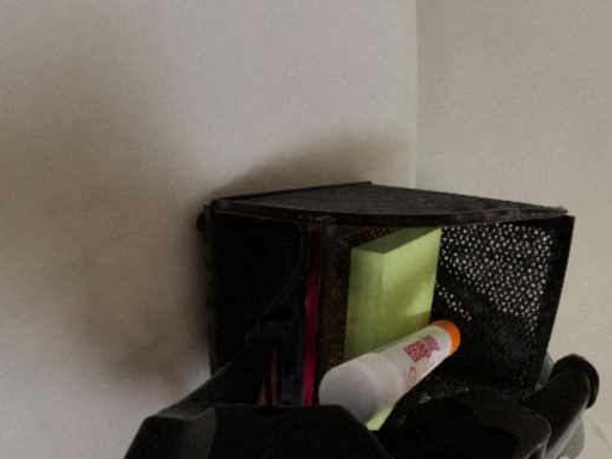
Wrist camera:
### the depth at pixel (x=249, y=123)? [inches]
5.7 in.

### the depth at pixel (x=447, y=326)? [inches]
6.3 in.

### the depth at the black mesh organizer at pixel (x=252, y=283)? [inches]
4.7 in.

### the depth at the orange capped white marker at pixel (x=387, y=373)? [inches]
3.3 in.

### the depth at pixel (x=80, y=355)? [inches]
3.6 in.

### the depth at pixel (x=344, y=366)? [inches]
3.2 in.

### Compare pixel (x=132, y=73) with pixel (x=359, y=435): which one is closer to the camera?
Pixel (x=359, y=435).

